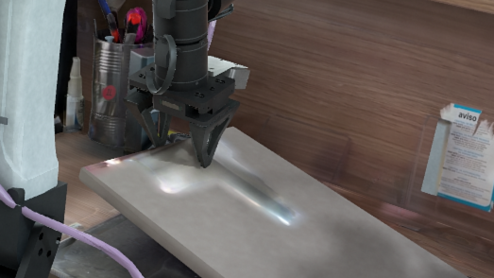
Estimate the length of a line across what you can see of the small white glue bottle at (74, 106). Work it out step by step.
True size ≈ 9.4 cm
Opposite edges: (74, 69), (74, 132)
Size in the image = 132 − 69 = 63 px
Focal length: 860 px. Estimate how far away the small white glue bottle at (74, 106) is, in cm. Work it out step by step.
Depth = focal length × true size / size in the image = 860 × 9.4 / 63 = 128.3 cm
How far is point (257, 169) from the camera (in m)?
1.002
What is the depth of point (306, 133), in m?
1.210
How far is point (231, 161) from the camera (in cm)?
100.3
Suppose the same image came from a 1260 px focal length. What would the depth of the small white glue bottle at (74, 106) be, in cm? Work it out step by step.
Depth = focal length × true size / size in the image = 1260 × 9.4 / 63 = 188.0 cm
